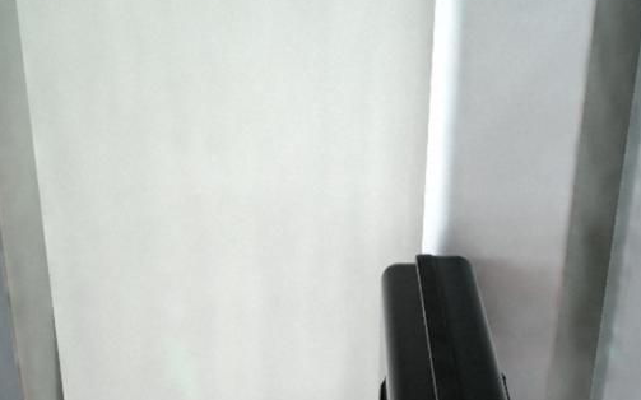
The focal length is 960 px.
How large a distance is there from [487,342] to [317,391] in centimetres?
6.6

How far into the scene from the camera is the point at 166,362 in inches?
6.02

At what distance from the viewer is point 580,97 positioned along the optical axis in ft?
0.349

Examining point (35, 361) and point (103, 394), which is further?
point (35, 361)

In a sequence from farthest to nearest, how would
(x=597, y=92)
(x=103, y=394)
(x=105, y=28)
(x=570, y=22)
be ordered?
(x=597, y=92)
(x=103, y=394)
(x=105, y=28)
(x=570, y=22)

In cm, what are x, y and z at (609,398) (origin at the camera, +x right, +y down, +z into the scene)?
(6.4, 4.4, 21.3)

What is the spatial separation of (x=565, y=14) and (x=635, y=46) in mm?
106

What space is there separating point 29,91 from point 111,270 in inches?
1.17

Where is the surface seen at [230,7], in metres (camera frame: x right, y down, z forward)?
(-0.012, -0.026, 0.130)

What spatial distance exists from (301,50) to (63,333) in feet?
0.189

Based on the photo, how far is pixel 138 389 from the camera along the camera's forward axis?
0.155 meters

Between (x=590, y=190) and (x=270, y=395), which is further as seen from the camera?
(x=590, y=190)

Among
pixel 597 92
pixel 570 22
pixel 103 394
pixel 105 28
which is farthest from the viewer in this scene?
pixel 597 92

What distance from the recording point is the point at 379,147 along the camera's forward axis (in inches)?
5.19

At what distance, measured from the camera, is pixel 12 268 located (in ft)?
0.583

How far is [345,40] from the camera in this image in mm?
128

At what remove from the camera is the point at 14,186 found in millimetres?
211

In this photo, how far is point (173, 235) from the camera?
0.144 m

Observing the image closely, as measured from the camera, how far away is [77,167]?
0.138 meters

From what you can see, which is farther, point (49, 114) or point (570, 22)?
point (49, 114)

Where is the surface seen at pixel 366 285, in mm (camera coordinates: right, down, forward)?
(7, 13, 141)

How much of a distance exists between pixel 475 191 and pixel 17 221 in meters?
0.129
